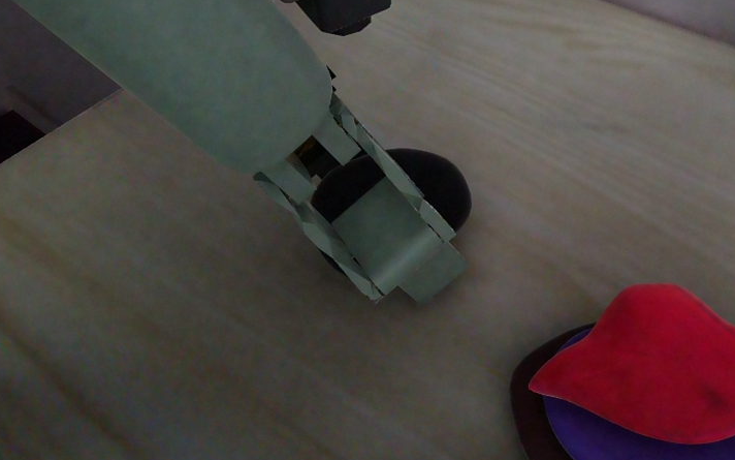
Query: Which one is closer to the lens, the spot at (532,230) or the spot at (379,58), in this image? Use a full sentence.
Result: When the spot at (532,230) and the spot at (379,58) are compared by distance to the camera, the closer is the spot at (532,230).
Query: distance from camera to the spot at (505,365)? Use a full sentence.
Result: Measured from the camera, the spot at (505,365) is 33.4 cm away.
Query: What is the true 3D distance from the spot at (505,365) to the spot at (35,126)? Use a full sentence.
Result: In the real scene, the spot at (505,365) and the spot at (35,126) are separated by 134.8 cm, point to point.
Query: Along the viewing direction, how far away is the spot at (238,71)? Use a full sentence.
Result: The spot at (238,71) appears at a camera distance of 23.3 cm.
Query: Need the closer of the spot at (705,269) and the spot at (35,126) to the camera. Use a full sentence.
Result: Comparing the spot at (705,269) with the spot at (35,126), the nearer to the camera is the spot at (705,269).
